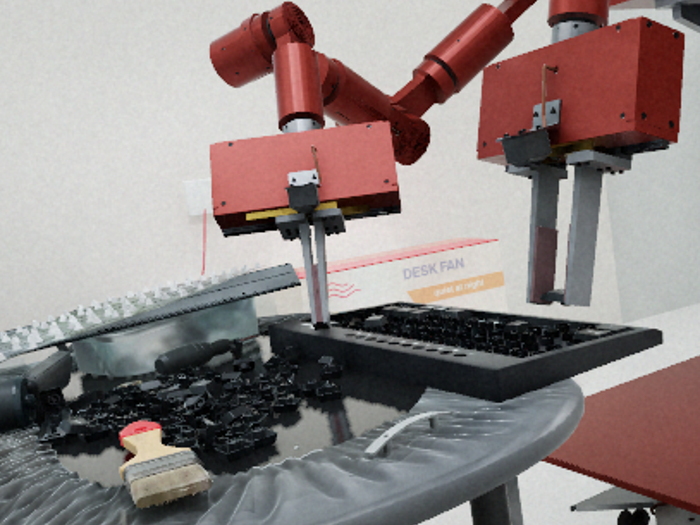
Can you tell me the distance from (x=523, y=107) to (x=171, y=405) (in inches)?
12.95

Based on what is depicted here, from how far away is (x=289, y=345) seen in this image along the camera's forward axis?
30.32 inches

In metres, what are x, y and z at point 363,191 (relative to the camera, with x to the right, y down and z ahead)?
(0.013, -0.062, 0.762)

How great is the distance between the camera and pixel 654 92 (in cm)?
52.0

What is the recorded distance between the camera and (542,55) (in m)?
0.595

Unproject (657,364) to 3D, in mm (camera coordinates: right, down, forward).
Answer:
(790, 262, 2137)

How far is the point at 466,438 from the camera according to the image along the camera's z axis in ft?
1.538

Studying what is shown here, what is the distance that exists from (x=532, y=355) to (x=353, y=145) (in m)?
0.299

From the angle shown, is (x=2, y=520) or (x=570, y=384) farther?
(x=570, y=384)

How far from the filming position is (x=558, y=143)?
1.872ft

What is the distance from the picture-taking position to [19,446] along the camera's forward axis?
0.596m

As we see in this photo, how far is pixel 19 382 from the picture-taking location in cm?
66.3

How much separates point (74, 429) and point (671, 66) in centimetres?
46.3

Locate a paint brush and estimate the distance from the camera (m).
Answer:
(174, 465), 0.461 m

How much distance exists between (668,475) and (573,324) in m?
0.263

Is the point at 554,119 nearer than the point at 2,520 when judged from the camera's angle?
No

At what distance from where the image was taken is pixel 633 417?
3.271 feet

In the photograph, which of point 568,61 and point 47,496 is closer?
point 47,496
